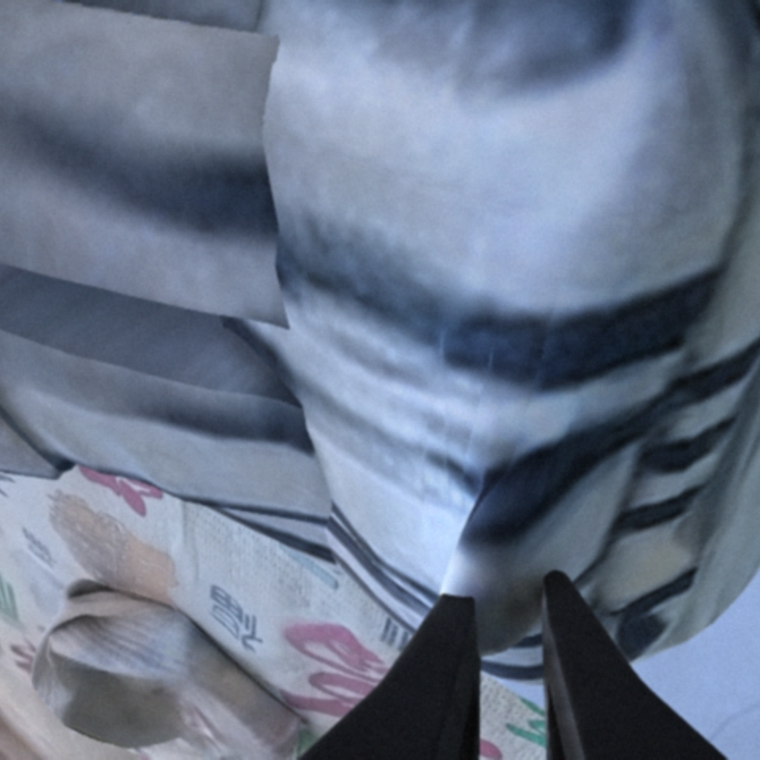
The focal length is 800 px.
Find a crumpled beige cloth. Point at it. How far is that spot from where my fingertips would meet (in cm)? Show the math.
Where the fingertips would meet: at (510, 604), depth ≈ 11.6 cm
Crumpled beige cloth: at (105, 662), depth ≈ 68.7 cm
Forward = object depth − fingertip depth = 68.7 − 11.6 = 57.1 cm
Right of the fingertips ≈ -32.4 cm
Down from the fingertips ≈ 21.0 cm
Distance = √(forward² + right² + down²) = √(57.1² + (-32.4)² + 21.0²) = 68.9 cm
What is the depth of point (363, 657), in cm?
57.8
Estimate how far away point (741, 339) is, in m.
0.11
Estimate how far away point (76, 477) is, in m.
0.66
